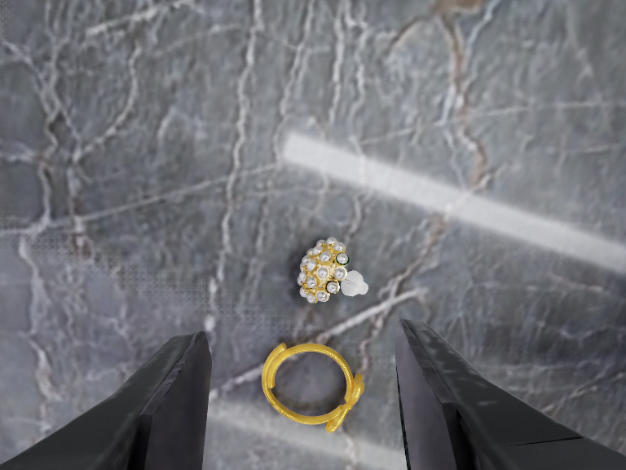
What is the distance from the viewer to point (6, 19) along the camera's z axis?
156 millimetres

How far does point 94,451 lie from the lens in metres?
0.087

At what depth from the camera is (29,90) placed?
0.161 m

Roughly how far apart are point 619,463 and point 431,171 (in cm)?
9.8

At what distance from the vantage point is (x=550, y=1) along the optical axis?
6.17 inches

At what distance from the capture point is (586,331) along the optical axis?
7.19 inches

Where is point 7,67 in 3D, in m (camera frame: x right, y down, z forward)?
(-0.065, -0.035, 0.160)

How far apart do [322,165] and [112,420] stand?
3.34 inches

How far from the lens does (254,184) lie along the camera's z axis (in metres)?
0.169

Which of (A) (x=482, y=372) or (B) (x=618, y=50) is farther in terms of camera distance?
(A) (x=482, y=372)

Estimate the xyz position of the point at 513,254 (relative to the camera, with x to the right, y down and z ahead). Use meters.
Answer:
(0.045, 0.005, 0.176)

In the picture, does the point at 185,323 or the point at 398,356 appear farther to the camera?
the point at 185,323

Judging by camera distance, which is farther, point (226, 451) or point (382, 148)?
point (226, 451)

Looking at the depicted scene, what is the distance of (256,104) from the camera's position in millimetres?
163

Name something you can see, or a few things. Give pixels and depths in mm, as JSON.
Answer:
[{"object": "small pearl earring", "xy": [323, 260], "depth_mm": 165}, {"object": "gold ring", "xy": [339, 417], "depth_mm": 183}]

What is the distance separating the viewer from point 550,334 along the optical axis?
18.3 centimetres

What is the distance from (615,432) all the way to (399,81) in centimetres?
10.3

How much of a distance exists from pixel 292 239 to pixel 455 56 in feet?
0.173
